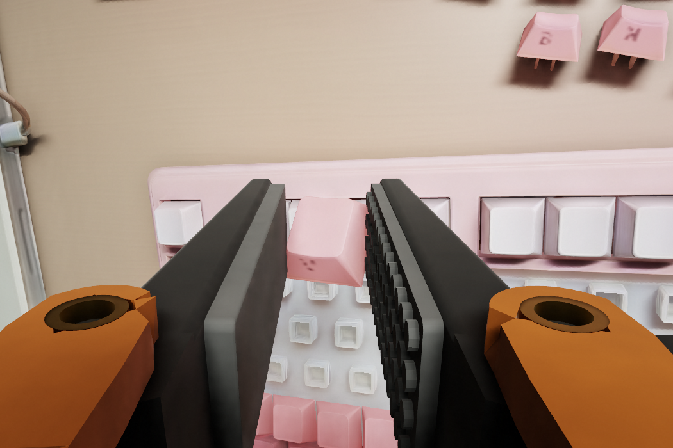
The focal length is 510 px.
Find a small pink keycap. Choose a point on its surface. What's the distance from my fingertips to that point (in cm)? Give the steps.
Where the fingertips would meet: pixel (325, 231), depth ≈ 10.9 cm
Small pink keycap: pixel (331, 433), depth ≈ 19.7 cm
Forward = object depth - fingertip depth = 19.7 - 10.9 = 8.8 cm
Right of the fingertips ≈ 0.5 cm
Down from the fingertips ≈ 7.5 cm
Distance = sqrt(forward^2 + right^2 + down^2) = sqrt(8.8^2 + 0.5^2 + 7.5^2) = 11.6 cm
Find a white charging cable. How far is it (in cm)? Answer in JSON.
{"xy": [13, 133], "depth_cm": 25.5}
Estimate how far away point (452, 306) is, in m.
0.049
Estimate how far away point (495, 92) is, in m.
0.183
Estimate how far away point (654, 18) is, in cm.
15.3
